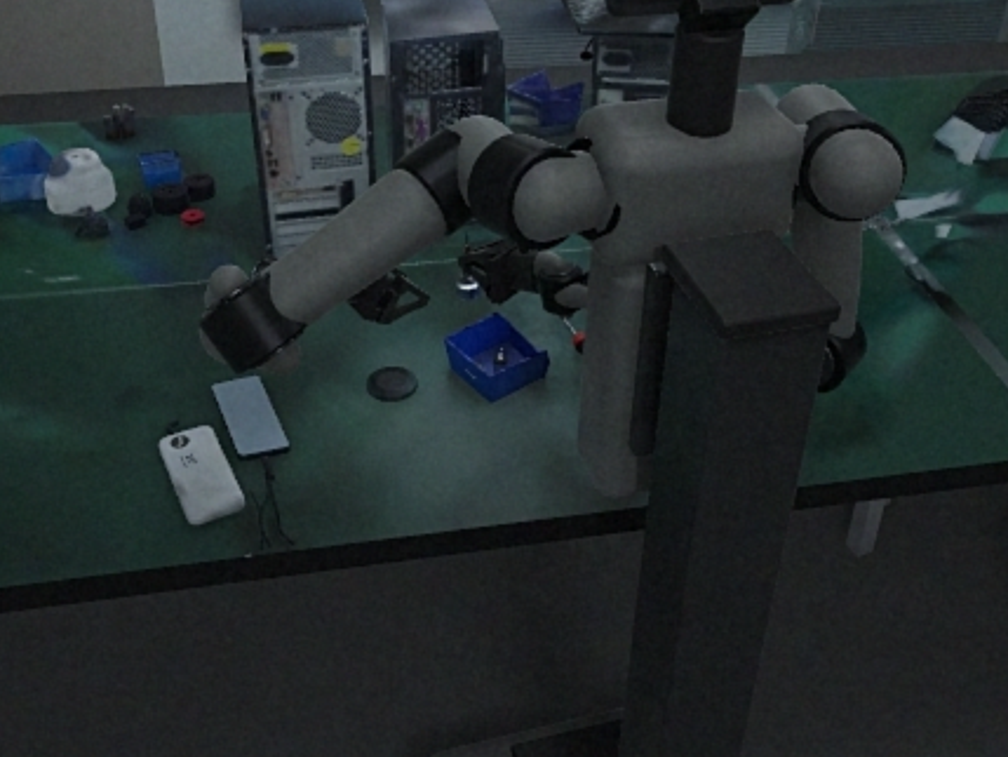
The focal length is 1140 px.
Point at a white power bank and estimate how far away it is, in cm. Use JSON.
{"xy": [191, 473], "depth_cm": 140.1}
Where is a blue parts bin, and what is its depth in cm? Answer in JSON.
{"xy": [525, 363], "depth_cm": 155.2}
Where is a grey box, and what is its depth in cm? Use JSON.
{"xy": [478, 31], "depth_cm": 179.6}
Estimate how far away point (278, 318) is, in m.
1.03
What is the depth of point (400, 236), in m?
1.05
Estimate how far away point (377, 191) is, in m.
1.06
